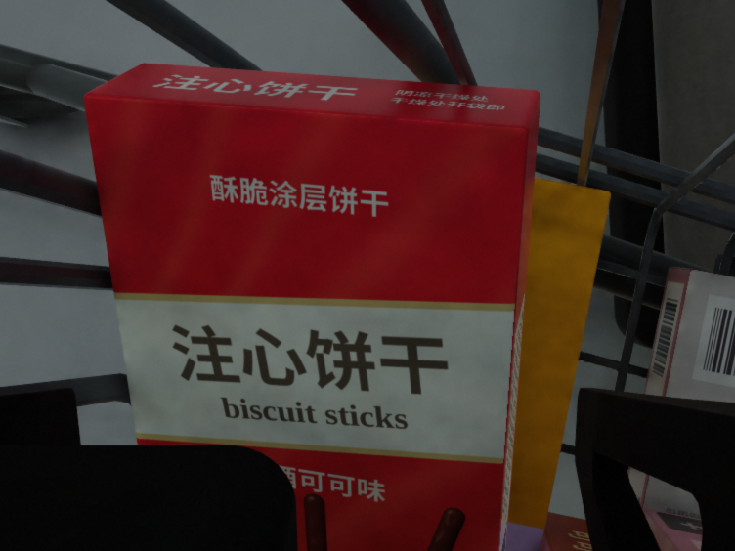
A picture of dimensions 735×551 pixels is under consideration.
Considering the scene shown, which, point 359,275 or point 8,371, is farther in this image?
point 8,371

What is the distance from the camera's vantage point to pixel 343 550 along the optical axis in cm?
20.1

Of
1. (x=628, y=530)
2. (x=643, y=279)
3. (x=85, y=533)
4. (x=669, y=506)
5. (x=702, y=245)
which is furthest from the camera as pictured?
(x=702, y=245)

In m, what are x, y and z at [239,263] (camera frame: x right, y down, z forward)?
(-0.024, -0.002, 0.173)

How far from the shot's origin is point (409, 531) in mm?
193

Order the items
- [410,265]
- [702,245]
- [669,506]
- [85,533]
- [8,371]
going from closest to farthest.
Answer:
1. [85,533]
2. [410,265]
3. [669,506]
4. [702,245]
5. [8,371]

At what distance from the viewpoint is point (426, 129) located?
15.2 centimetres

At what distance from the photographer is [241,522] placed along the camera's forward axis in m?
0.074

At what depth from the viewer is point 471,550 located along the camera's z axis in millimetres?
191

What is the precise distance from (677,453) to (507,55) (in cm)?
61.5

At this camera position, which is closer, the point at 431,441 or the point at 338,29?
the point at 431,441

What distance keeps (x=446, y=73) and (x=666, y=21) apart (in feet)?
1.303

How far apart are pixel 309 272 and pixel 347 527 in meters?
0.061

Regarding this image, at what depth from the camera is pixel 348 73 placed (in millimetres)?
681

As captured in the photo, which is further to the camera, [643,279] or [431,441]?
[643,279]

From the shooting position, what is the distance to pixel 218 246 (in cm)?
17.3

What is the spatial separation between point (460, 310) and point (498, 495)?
0.043m

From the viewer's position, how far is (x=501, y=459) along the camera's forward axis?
179mm

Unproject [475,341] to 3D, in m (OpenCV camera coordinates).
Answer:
(0.020, 0.012, 0.168)

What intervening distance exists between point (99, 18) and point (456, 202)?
57.6 centimetres

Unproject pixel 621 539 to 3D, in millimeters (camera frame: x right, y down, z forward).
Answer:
(39, 41, 140)

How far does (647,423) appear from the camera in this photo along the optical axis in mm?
120

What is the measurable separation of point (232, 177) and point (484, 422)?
6.6cm
